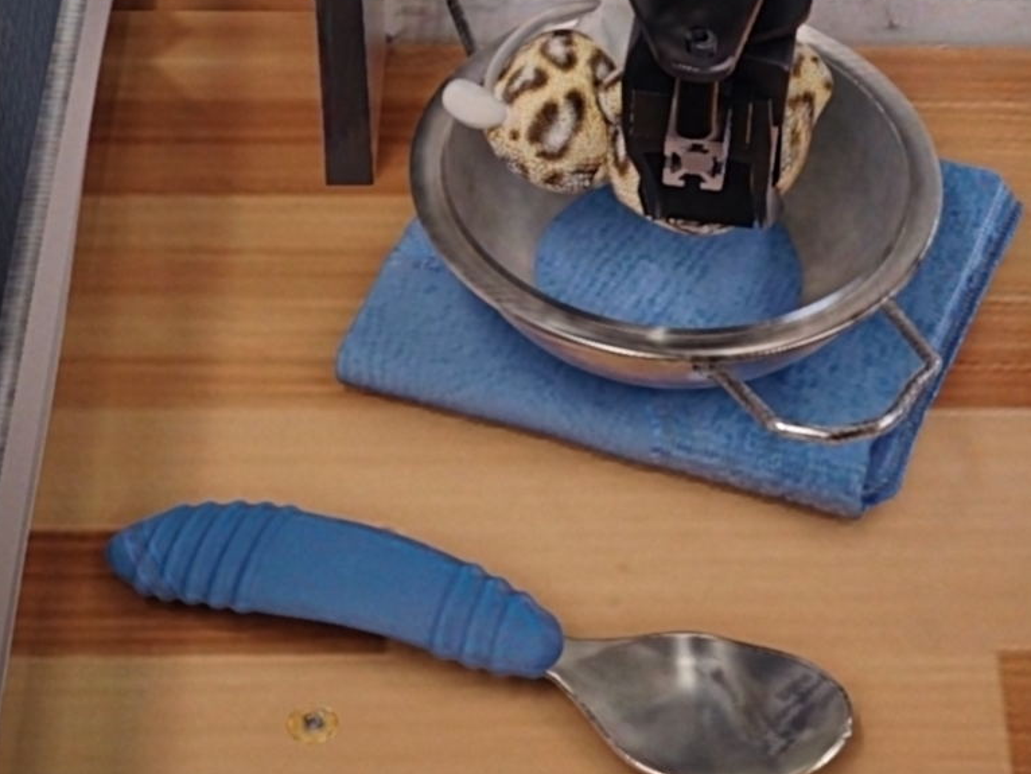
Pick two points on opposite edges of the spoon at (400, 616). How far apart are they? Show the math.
Physical size ≈ 13.1 cm
Edges: (121, 531), (839, 751)
Size in the image = √((839 − 121)² + (751 − 531)²) = 751 px
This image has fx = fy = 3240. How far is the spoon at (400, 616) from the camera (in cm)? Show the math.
Distance = focal length × physical size ÷ size in the image = 3240 × 13.1 ÷ 751 = 56.5 cm
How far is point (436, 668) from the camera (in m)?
0.555
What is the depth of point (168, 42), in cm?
68.0
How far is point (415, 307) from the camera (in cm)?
60.9
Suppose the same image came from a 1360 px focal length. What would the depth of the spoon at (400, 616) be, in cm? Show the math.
Distance = focal length × physical size ÷ size in the image = 1360 × 13.1 ÷ 751 = 23.7 cm
